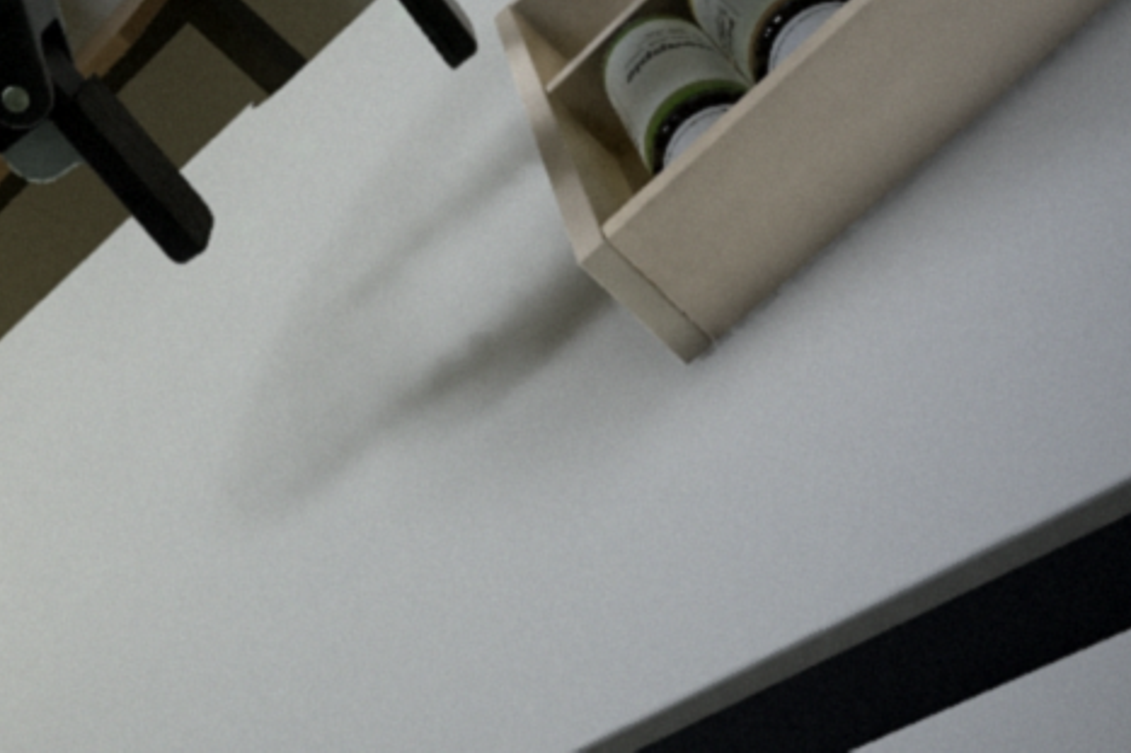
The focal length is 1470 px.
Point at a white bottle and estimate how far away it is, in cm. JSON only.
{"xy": [650, 83], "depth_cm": 27.2}
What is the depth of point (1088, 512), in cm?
16.2
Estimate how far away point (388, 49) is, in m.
0.64
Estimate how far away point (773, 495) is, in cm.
20.5
